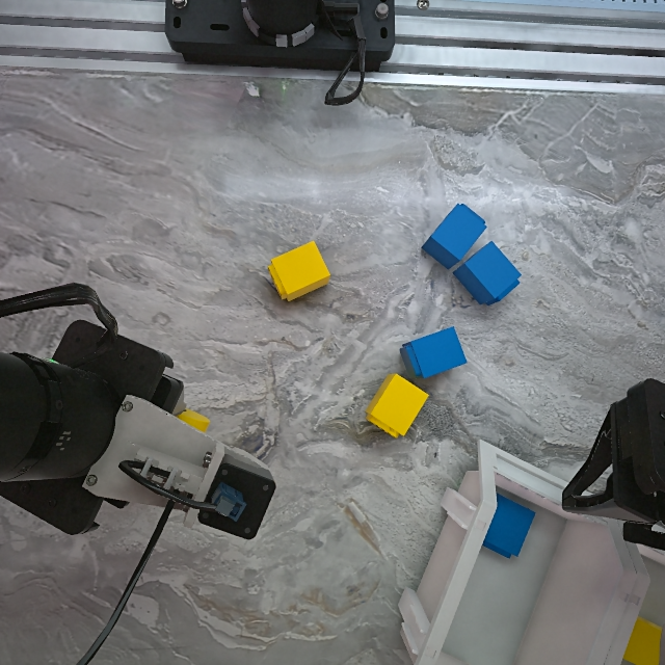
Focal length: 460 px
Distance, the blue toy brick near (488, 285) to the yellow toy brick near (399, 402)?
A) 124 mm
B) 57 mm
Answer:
A
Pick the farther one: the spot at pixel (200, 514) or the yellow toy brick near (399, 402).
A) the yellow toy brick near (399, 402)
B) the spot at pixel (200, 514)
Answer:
A
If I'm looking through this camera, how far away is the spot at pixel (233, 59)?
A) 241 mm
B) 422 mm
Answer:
B
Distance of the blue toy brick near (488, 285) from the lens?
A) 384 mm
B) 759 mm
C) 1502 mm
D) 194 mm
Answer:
A
